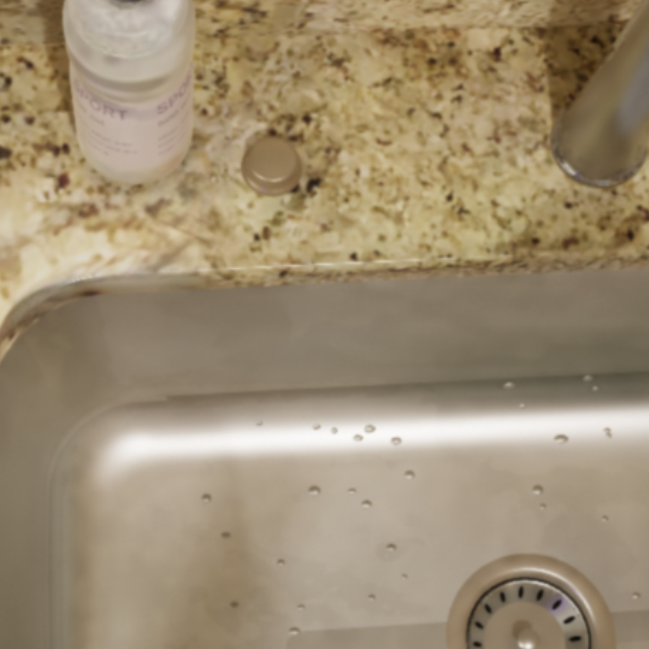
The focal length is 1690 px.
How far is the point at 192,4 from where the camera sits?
86.1 centimetres

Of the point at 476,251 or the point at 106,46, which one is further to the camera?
the point at 476,251

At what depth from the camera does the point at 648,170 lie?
40.13 inches

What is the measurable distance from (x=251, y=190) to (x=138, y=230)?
0.232ft

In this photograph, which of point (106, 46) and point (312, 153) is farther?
point (312, 153)

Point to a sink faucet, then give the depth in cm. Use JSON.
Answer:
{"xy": [593, 152], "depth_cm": 98.1}

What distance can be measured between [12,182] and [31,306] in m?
0.077

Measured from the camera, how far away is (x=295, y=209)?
0.992m

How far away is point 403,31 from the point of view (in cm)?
103.4

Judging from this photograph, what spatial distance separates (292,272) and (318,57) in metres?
0.137

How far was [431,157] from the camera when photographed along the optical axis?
1.010 m

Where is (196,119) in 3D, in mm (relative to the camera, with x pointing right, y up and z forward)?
(-76, 121, 1005)

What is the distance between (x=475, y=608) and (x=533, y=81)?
0.356 metres

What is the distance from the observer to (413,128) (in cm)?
101.5

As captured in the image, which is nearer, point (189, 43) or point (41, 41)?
point (189, 43)

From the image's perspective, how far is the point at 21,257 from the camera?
3.177 ft

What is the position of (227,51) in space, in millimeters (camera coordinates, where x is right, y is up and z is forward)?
(-58, 164, 1021)

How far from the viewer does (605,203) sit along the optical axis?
1010 millimetres

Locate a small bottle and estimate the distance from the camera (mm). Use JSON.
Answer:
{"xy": [140, 104], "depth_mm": 887}
